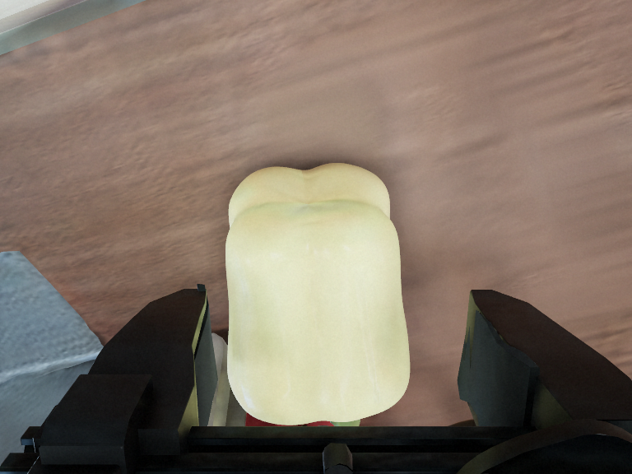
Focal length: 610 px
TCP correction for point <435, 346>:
3.2 centimetres to the right and 3.0 centimetres down
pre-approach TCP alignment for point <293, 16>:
1.0 centimetres to the left and 6.6 centimetres up
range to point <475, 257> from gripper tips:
5.4 centimetres
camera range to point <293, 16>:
12.5 centimetres
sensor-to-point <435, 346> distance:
19.0 centimetres
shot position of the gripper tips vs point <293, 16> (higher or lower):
lower
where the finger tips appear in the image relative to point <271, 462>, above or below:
above
